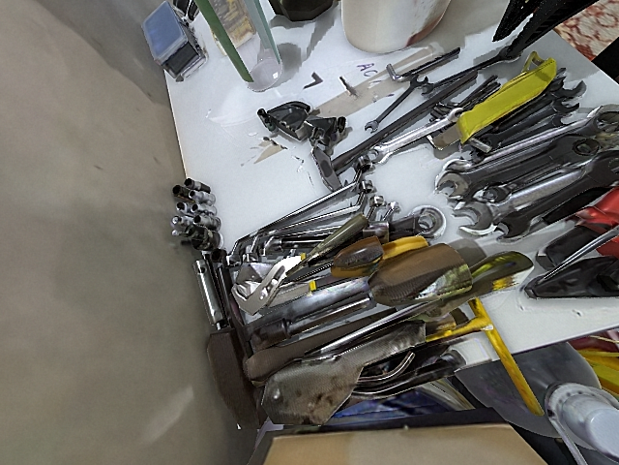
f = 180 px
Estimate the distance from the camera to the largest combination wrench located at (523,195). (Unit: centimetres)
~20.6 cm
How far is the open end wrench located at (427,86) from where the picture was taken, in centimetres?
~26.1 cm
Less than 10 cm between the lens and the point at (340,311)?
no
